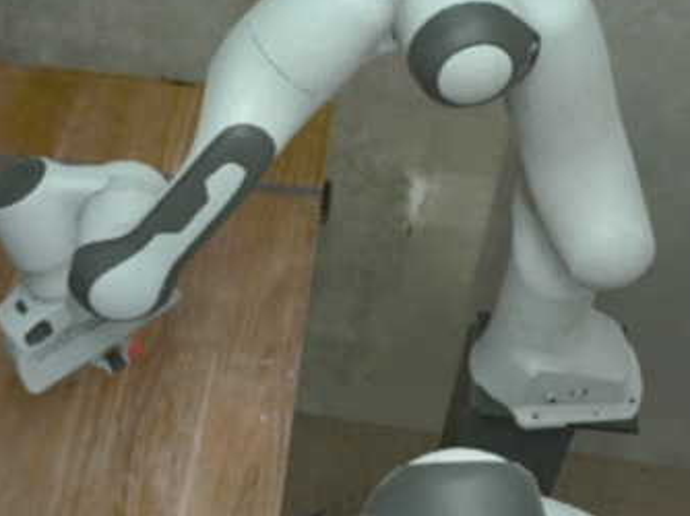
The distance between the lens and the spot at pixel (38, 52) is 1.92m.
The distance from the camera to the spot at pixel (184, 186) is 1.09m.
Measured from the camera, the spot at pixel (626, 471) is 2.53m away.
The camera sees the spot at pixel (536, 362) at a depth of 1.48m.
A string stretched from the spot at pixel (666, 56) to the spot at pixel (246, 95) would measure 0.93m.
